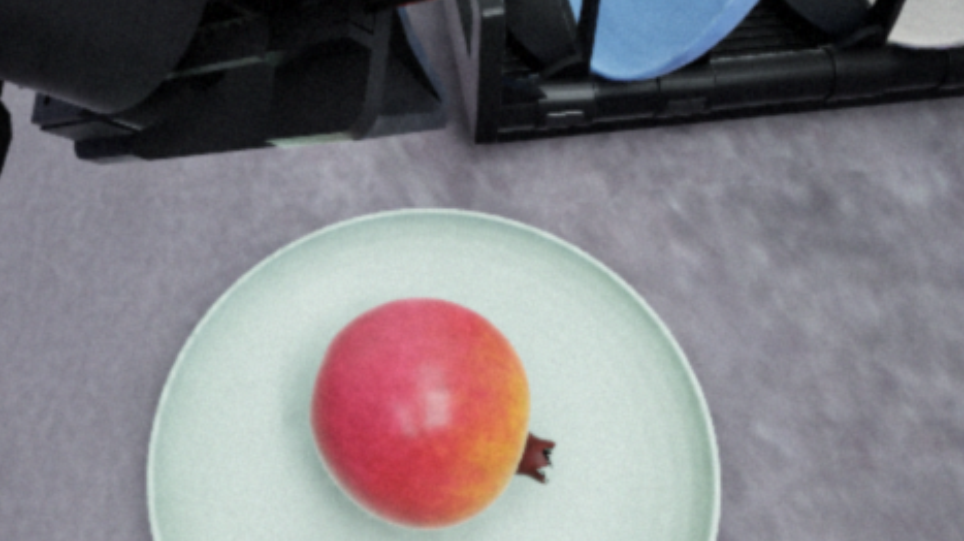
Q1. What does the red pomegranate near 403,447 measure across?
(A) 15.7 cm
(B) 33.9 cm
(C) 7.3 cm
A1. C

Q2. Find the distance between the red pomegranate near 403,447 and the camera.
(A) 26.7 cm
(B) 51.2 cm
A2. A

